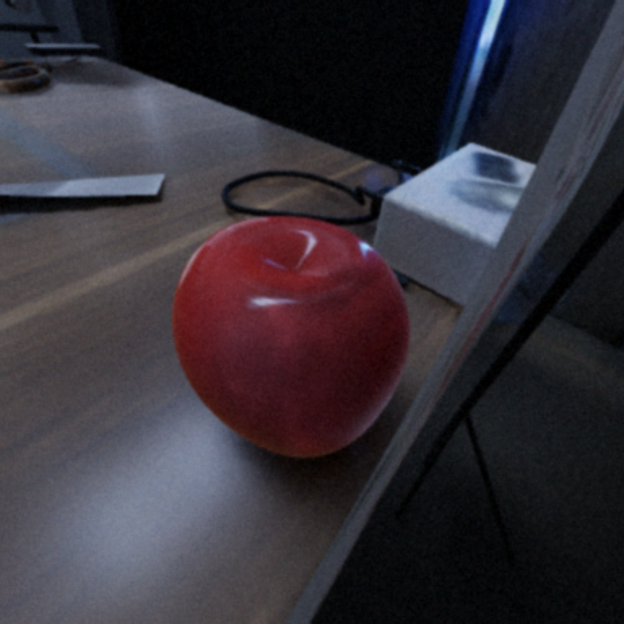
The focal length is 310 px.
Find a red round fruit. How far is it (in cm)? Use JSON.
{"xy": [288, 288], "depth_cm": 7.4}
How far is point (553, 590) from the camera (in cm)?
78.6
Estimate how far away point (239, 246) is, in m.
0.083
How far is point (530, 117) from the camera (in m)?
1.162
